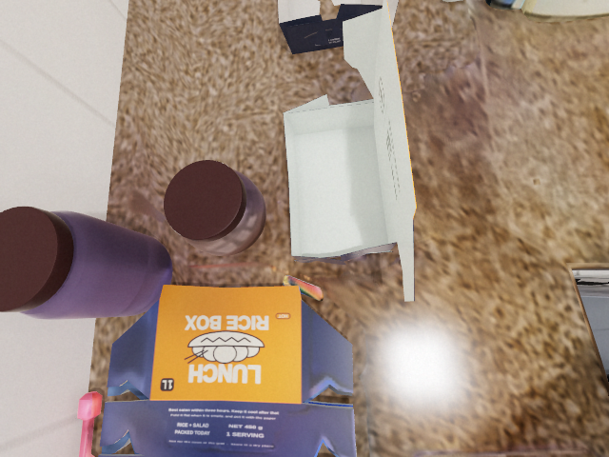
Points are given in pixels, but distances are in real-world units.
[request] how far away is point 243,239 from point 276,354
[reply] 0.136 metres
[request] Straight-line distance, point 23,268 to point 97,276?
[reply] 0.054 metres
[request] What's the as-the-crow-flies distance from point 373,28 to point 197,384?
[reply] 0.405 metres
